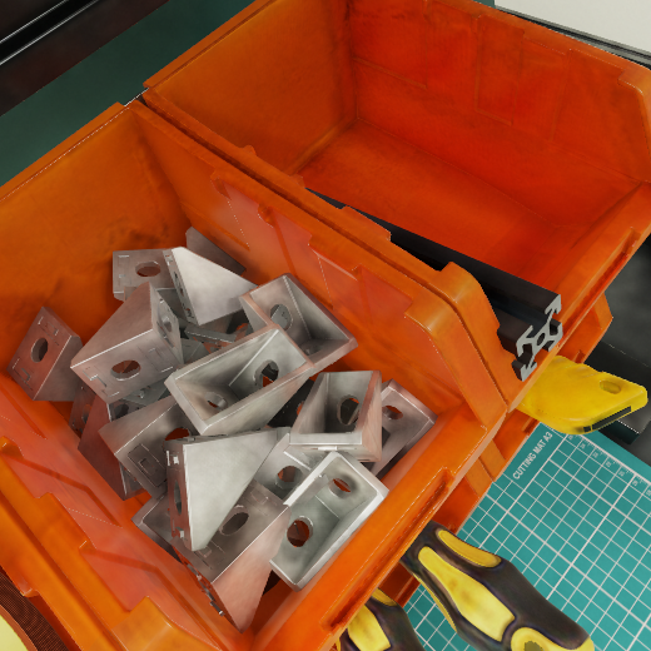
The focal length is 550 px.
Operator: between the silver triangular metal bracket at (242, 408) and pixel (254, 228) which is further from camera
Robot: Pixel (254, 228)
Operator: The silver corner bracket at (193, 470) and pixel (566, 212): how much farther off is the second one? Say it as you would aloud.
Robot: Three inches
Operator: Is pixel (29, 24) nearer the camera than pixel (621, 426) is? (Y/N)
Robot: Y
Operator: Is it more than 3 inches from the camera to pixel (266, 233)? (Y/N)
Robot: Y
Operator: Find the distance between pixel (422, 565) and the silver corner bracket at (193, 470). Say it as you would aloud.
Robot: Four inches
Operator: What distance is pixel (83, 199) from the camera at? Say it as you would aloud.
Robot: Eight inches
